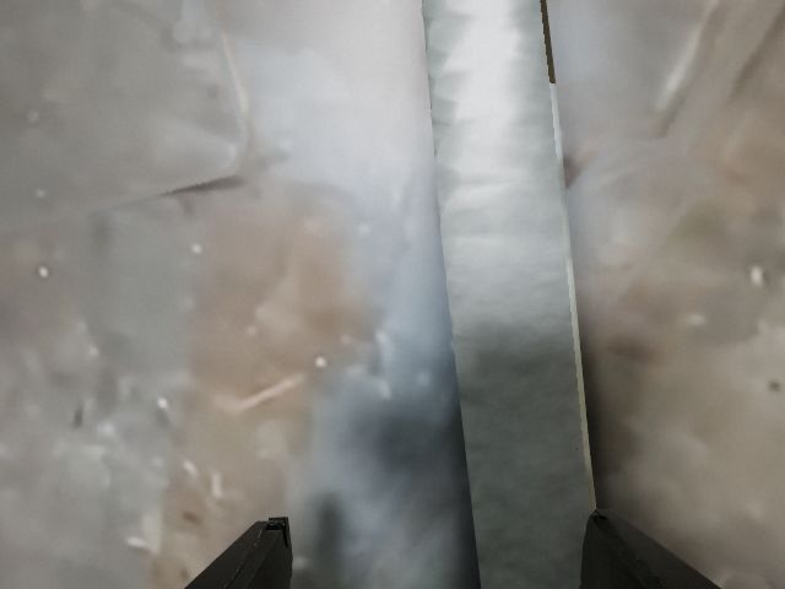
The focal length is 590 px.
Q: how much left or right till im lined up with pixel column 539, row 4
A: Best guess: 0.018 m right.
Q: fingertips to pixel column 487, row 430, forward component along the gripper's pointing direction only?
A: About 0.021 m along the axis.
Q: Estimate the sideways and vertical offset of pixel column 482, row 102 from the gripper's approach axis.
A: You'd move 0.008 m right and 0.066 m up.
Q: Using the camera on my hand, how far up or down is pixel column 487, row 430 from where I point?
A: Nudge it 0.008 m up.
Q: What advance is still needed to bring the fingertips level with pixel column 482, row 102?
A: 0.037 m along the approach axis.
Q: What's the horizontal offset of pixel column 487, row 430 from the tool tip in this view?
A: Something like 0.011 m right.
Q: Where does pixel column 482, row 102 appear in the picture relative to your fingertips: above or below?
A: In the picture, pixel column 482, row 102 is above the fingertips.
